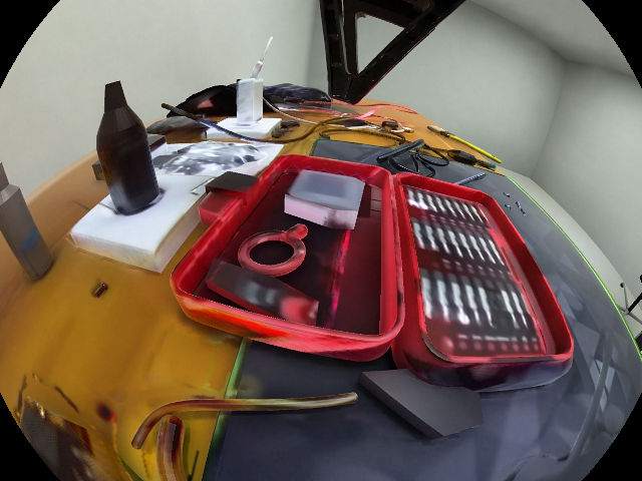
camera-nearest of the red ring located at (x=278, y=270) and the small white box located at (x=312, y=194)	the red ring
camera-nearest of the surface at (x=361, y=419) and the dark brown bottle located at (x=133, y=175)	the surface at (x=361, y=419)
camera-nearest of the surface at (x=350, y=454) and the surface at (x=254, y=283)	the surface at (x=350, y=454)
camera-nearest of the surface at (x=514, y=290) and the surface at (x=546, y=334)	the surface at (x=546, y=334)
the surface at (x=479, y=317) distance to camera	9.5 cm
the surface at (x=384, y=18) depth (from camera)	10.4 cm
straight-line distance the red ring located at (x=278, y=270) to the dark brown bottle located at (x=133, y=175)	11.8 cm
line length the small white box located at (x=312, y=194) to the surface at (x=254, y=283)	7.3 cm
